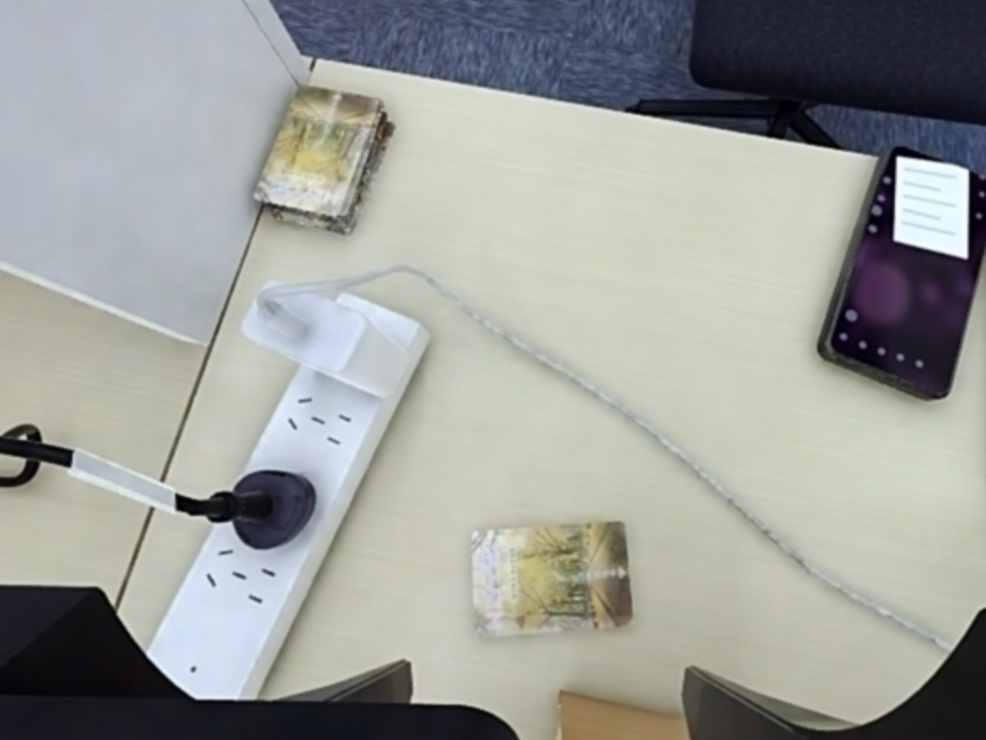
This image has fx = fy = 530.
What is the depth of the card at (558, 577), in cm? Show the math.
Physical size ≈ 8.6 cm
Endpoints: (472, 584), (630, 573)
Size in pixels = √((630 − 472)² + (584 − 573)²) = 158 px
Depth = focal length × physical size ÷ size in pixels = 530 × 8.6 ÷ 158 = 28.8 cm
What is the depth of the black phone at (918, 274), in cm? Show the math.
Physical size ≈ 8.0 cm
Endpoints: (846, 250), (975, 293)
Size in pixels = √((975 − 846)² + (293 − 250)²) = 136 px
Depth = focal length × physical size ÷ size in pixels = 530 × 8.0 ÷ 136 = 31.2 cm
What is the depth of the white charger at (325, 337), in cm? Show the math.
Physical size ≈ 2.9 cm
Endpoints: (313, 368), (340, 305)
Size in pixels = √((340 − 313)² + (368 − 305)²) = 69 px
Depth = focal length × physical size ÷ size in pixels = 530 × 2.9 ÷ 69 = 22.3 cm
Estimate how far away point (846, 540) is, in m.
0.302
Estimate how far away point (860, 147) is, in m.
1.211
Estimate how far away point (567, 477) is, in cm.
30.6
